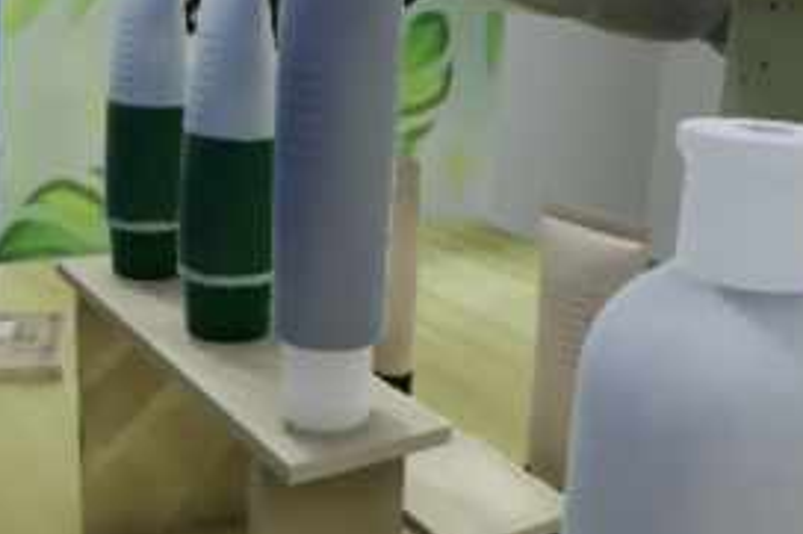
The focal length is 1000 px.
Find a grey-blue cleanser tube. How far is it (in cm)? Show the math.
Position in the image: (329, 234)
Edge pixels: (274, 104), (397, 110)
Span in the image = sqrt((397 - 274)^2 + (110 - 104)^2) = 123 px
Actual span ≈ 3.0 cm
Depth = focal length * actual span / span in the image = 1000 * 3.0 / 123 = 24.4 cm
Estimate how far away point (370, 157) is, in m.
0.238
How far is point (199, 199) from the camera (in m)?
0.302
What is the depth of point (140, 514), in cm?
41.6
